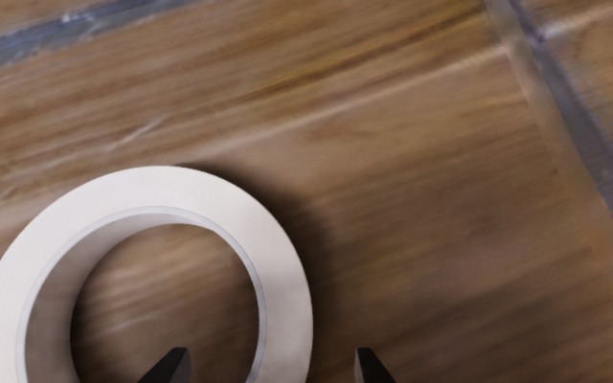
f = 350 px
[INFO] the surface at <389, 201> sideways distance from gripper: Right by 4.7 centimeters
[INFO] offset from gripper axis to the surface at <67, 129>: Left by 10.2 centimeters, then up by 5.2 centimeters
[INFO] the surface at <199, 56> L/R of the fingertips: Left
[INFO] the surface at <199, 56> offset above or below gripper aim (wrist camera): Up by 8.4 centimeters
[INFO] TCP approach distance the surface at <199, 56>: 10.8 centimeters
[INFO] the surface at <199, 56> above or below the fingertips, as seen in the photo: Above
